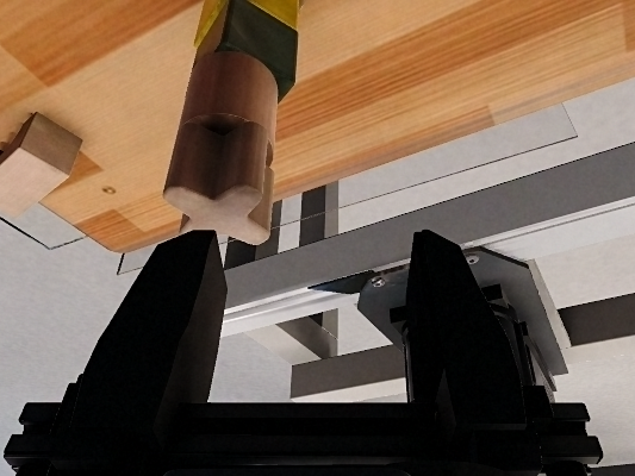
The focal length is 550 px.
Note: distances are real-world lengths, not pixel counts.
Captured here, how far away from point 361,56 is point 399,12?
0.028 m

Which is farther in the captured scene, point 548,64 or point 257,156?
point 548,64

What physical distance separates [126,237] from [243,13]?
0.252 m

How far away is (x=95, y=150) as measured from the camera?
1.054 ft

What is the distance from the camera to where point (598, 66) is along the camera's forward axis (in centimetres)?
26.7

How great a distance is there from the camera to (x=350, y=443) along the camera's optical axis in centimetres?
9.1

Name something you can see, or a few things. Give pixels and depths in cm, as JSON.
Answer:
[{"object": "plain wooden arch block", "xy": [7, 177], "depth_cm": 30.0}, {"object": "plain wooden cylinder", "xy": [243, 82], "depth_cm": 15.9}, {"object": "green block", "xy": [271, 37], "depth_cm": 18.0}]

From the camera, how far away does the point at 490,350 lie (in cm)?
9.2

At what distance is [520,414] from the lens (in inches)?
3.29

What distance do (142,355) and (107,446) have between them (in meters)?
0.016

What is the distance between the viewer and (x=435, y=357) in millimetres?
94

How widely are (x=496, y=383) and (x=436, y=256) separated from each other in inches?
1.22

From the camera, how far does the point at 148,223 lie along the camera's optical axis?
1.237 feet

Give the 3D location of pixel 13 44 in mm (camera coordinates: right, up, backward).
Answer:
(-146, 93, -265)

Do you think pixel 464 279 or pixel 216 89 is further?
pixel 216 89

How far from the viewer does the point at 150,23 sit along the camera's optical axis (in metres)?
0.254

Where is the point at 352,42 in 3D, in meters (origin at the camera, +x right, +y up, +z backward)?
(0.016, 0.093, -0.259)

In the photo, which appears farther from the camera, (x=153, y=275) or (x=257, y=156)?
(x=257, y=156)
